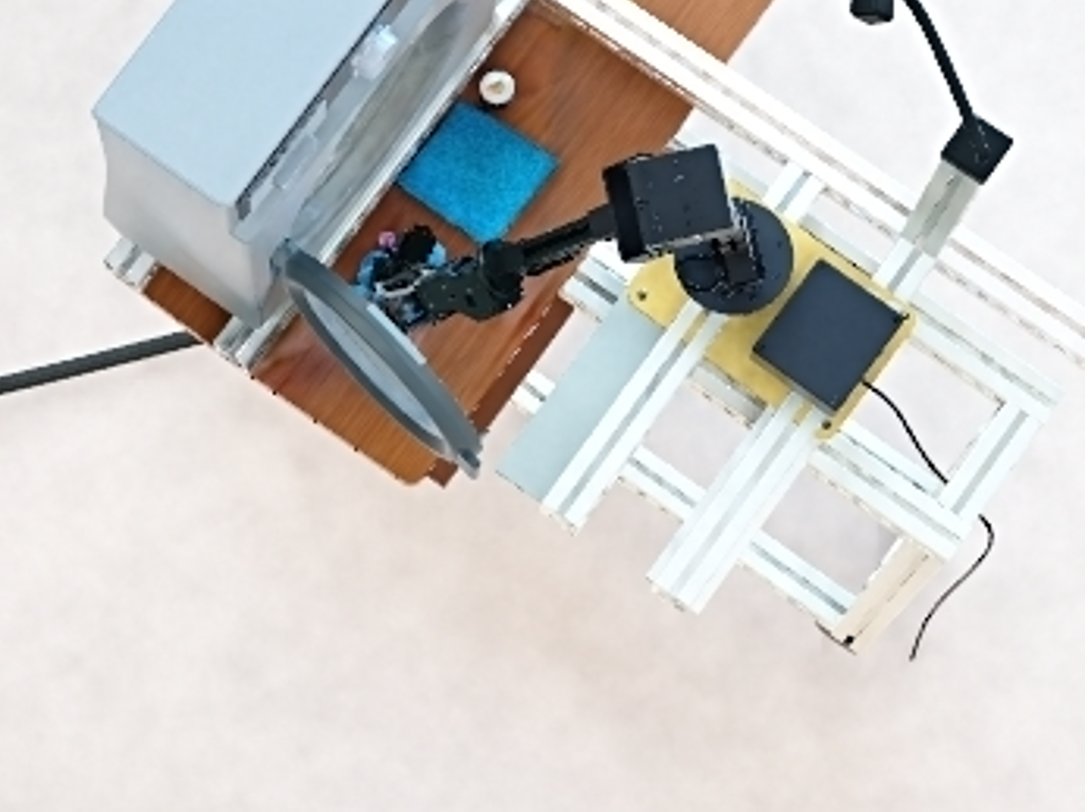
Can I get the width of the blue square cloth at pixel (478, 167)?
Around 0.10 m across.
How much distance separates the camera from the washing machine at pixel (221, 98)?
That's 3.20 m.
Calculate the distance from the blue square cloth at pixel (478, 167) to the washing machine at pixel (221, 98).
Straight line: 0.51 m.
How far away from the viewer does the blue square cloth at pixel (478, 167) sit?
It's roughly 3.66 m from the lens.
